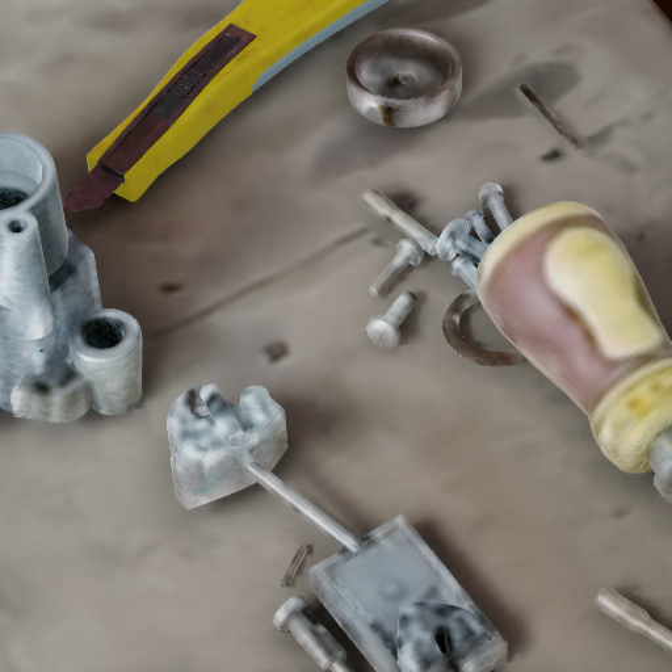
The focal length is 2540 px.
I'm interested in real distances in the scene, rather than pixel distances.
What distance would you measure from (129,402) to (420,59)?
0.124m

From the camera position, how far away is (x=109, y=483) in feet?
1.753

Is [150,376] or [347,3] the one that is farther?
[347,3]

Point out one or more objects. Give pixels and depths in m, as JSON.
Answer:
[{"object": "curved brown ring", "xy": [457, 344], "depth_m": 0.551}, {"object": "yellow utility knife", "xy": [297, 26], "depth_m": 0.611}, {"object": "screw", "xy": [315, 634], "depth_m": 0.499}, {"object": "round cap", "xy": [415, 88], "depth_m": 0.606}]

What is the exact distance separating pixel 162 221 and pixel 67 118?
4.3cm

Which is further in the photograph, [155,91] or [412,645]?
[155,91]

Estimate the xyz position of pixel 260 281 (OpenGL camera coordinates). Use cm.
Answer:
(-1.7, 1.2, -57.1)

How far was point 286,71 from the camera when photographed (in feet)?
2.020

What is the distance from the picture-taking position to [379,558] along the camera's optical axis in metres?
0.512

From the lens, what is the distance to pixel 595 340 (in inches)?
20.45

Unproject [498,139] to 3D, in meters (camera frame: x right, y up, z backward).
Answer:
(0.038, 0.046, -0.597)

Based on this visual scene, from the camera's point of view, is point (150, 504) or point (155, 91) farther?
point (155, 91)

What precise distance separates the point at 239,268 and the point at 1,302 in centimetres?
7.1

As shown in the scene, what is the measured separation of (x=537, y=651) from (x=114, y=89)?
0.190 metres

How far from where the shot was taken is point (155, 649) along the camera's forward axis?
19.93 inches

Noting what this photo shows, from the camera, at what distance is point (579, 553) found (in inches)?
20.36

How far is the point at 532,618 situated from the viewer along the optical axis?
1.664 feet

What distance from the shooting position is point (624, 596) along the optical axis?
51.0 centimetres
